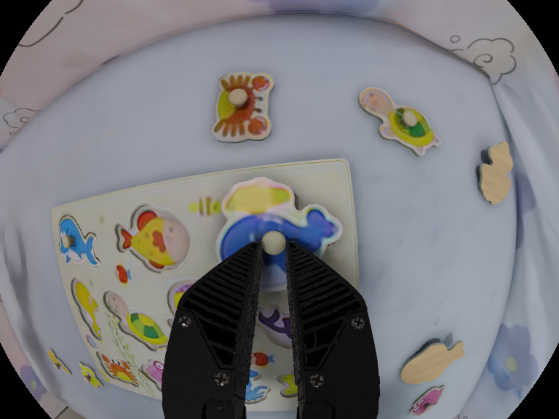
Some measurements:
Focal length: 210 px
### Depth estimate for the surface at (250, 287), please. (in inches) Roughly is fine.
3 inches

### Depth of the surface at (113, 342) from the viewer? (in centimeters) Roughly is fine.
14 centimeters

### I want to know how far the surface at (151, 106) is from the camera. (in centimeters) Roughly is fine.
14 centimeters

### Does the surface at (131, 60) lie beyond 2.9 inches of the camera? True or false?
True

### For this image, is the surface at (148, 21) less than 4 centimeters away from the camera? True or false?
False

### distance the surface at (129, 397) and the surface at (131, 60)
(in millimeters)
400 millimeters

